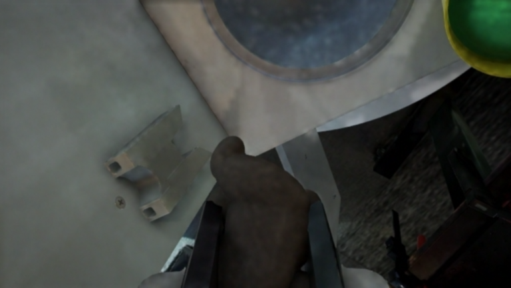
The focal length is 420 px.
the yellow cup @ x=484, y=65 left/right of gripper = right
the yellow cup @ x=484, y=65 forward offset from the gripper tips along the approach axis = 4.6 inches
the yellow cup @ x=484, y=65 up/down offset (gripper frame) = up: 0.4 inches
